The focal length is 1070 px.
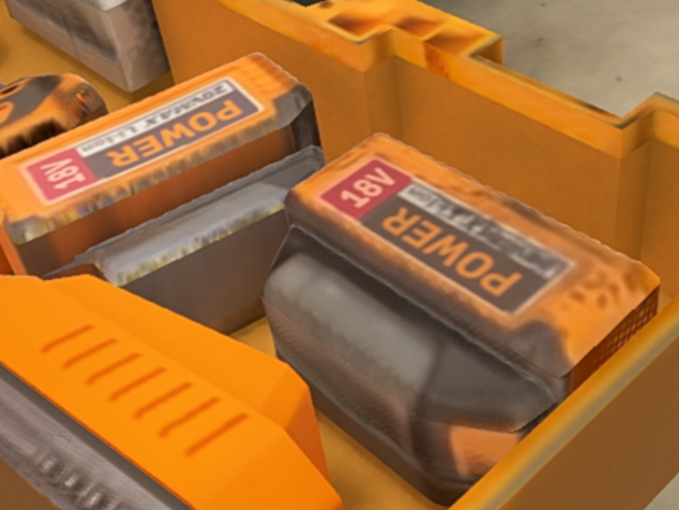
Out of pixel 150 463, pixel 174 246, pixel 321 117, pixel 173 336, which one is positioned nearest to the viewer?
pixel 150 463

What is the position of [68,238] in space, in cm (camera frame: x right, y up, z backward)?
(-9.3, 0.6, -36.7)

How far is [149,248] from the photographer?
367mm

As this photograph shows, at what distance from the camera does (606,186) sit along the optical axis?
1.180 ft

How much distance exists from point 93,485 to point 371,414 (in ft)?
0.31

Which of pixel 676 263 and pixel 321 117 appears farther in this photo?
pixel 321 117

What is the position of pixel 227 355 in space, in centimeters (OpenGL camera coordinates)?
(-3.0, -2.7, -29.1)

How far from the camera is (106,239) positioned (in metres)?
0.38

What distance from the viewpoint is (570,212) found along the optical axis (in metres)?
0.38

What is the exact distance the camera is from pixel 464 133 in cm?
40.5

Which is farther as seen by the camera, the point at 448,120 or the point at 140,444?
the point at 448,120

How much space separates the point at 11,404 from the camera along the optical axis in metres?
0.28

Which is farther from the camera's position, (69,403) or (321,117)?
(321,117)

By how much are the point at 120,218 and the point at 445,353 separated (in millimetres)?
134

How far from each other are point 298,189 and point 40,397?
0.12 m

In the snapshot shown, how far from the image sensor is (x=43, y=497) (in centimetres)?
25.9

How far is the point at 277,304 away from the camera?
13.12 inches

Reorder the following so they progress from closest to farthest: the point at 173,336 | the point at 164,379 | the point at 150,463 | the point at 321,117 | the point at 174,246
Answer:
the point at 150,463, the point at 164,379, the point at 173,336, the point at 174,246, the point at 321,117

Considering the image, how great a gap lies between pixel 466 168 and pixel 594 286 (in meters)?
0.12

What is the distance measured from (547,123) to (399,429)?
0.404 ft

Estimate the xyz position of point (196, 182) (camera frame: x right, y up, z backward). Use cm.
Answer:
(-5.1, 2.6, -38.1)

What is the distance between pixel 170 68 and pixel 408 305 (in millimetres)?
261

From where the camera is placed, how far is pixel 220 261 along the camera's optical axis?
377 millimetres
